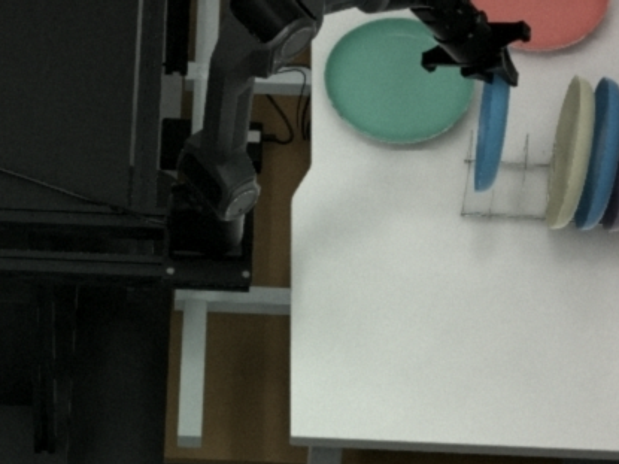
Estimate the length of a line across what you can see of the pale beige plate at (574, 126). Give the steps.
Physical span ≈ 19.2 cm
Edges: (558, 228), (584, 77)
Span in the image = √((584 - 558)² + (228 - 77)²) = 153 px
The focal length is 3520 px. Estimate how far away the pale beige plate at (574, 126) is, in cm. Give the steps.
Distance = focal length × physical span / span in the image = 3520 × 19.2 / 153 = 441.7 cm
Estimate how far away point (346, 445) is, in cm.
441.3
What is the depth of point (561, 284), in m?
4.508
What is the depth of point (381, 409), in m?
4.418
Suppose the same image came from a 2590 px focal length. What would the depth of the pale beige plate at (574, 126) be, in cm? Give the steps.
Distance = focal length × physical span / span in the image = 2590 × 19.2 / 153 = 325.0 cm
